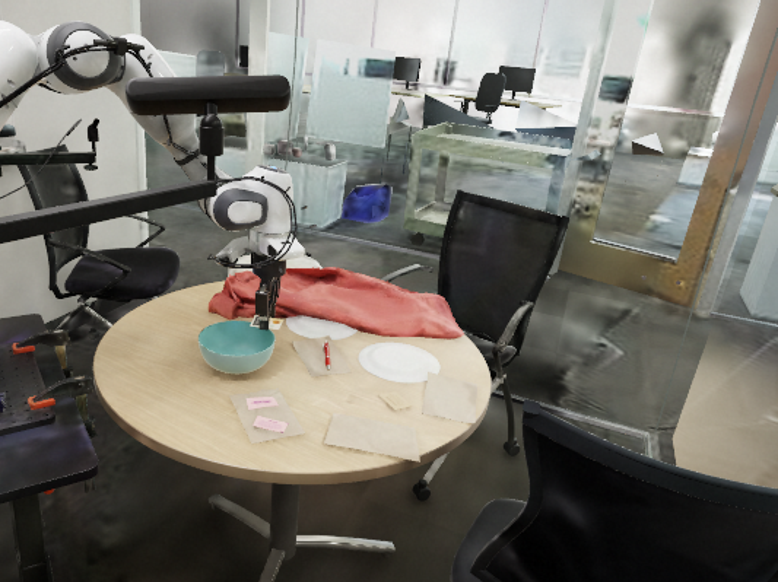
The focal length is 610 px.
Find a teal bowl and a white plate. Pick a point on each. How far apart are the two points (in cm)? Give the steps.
Teal bowl: pixel (244, 343), depth ≈ 143.6 cm
White plate: pixel (405, 359), depth ≈ 143.0 cm
Gap across the image ≈ 37.9 cm
Depth gap = 143.6 - 143.0 = 0.6 cm
Distance = sqrt(gap across the image^2 + depth gap^2) = sqrt(37.9^2 + 0.6^2) = 37.9 cm
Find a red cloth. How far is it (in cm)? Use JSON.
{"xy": [321, 301], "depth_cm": 159.3}
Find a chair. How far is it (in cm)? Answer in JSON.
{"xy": [504, 254], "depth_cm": 220.2}
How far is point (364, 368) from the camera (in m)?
1.400
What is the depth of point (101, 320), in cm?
239.9
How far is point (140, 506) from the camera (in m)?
1.943
